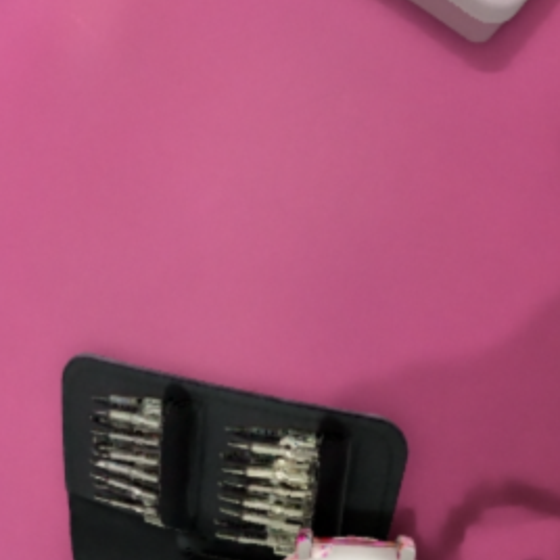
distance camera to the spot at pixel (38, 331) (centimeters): 14
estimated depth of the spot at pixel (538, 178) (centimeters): 11
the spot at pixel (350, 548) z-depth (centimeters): 10
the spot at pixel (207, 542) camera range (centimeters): 14
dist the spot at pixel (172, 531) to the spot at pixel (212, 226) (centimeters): 10
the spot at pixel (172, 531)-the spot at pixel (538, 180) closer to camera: spot at pixel (538, 180)
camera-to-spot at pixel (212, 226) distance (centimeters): 13
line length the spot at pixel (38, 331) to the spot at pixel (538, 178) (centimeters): 16
